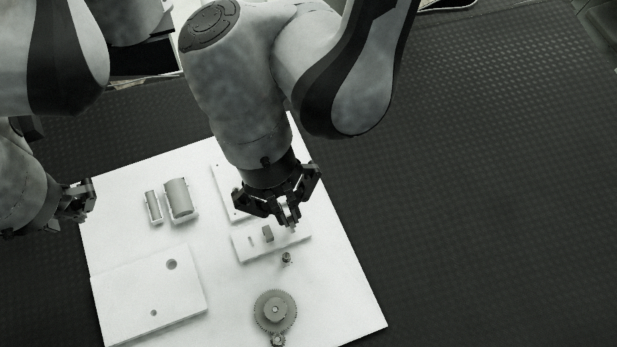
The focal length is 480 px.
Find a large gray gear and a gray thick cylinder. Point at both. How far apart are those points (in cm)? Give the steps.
Large gray gear: at (269, 301), depth ≈ 68.7 cm
Gray thick cylinder: at (179, 196), depth ≈ 74.3 cm
Offset in the image plane ≈ 20.1 cm
Depth offset = 74.3 - 68.7 = 5.6 cm
Distance = √(offset in the image plane² + depth offset²) = √(20.1² + 5.6²) = 20.9 cm
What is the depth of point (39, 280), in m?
0.735
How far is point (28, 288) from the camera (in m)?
0.730
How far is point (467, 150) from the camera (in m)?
0.805
